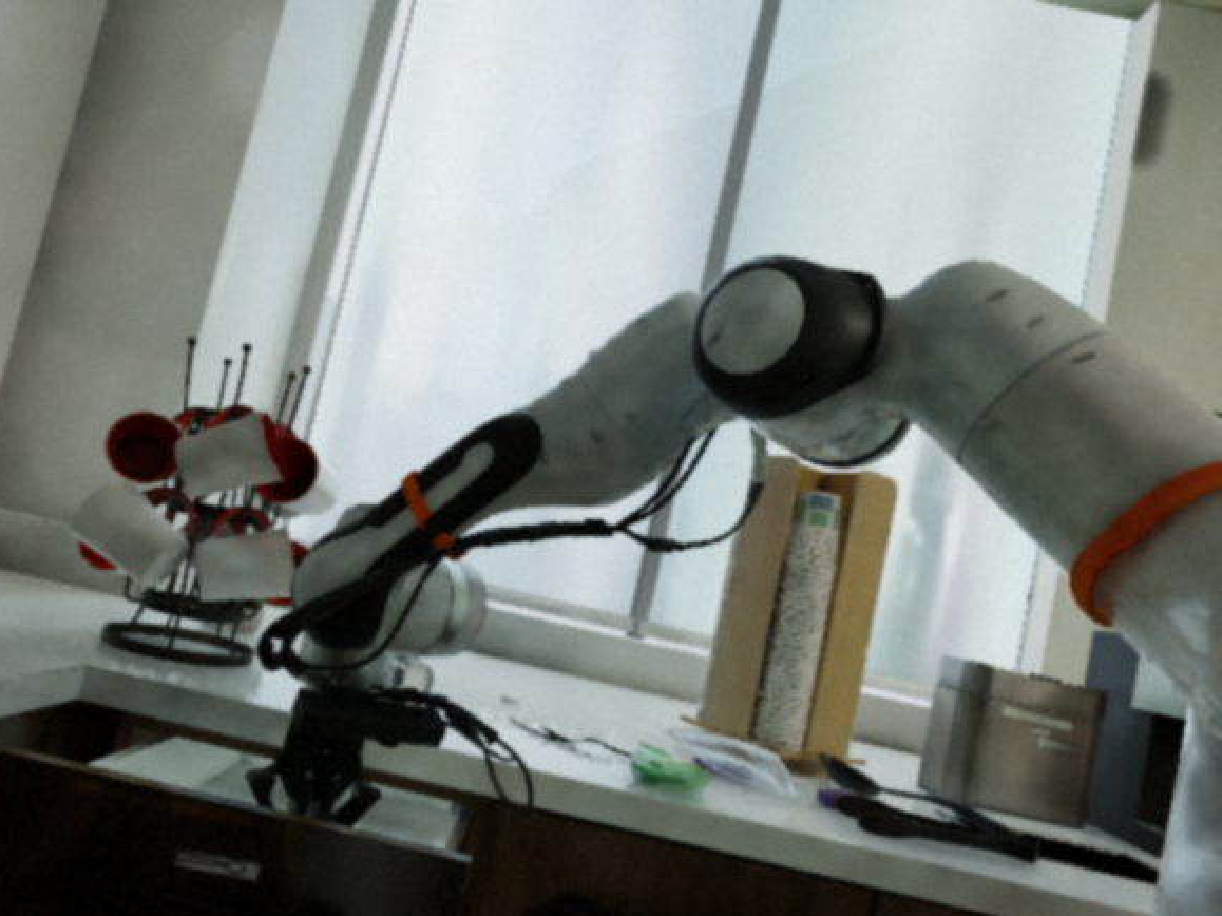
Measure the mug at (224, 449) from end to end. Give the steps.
Real span ≈ 13.3 cm
Edge pixels: (175, 459), (280, 438)
Span in pixels = sqrt((280 - 175)^2 + (459 - 438)^2) = 107 px
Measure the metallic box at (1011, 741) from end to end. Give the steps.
Real span ≈ 21.8 cm
Edge pixels: (997, 812), (1026, 673)
Span in pixels = sqrt((1026 - 997)^2 + (812 - 673)^2) = 142 px
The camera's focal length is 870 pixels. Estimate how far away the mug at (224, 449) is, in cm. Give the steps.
Depth = focal length * real span / span in pixels = 870 * 13.3 / 107 = 108.1 cm
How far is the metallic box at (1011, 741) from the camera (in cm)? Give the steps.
Depth = focal length * real span / span in pixels = 870 * 21.8 / 142 = 133.6 cm
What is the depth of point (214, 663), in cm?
109.7
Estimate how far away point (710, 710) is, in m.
1.375
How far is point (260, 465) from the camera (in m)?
1.046
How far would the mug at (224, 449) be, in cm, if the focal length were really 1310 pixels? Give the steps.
Depth = focal length * real span / span in pixels = 1310 * 13.3 / 107 = 162.8 cm
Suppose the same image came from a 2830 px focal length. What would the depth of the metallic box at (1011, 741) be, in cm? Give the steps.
Depth = focal length * real span / span in pixels = 2830 * 21.8 / 142 = 434.5 cm
